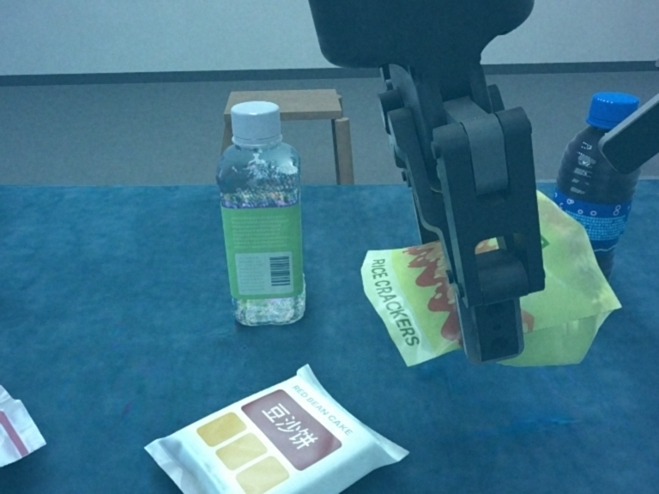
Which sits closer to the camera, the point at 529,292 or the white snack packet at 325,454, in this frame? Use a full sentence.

For the point at 529,292 versus the white snack packet at 325,454, closer to the camera is the point at 529,292.

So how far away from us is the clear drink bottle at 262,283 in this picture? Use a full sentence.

The range from the camera to the clear drink bottle at 262,283 is 41.7 centimetres.

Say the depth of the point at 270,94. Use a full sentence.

Seen from the camera, the point at 270,94 lies at a depth of 212.0 centimetres.

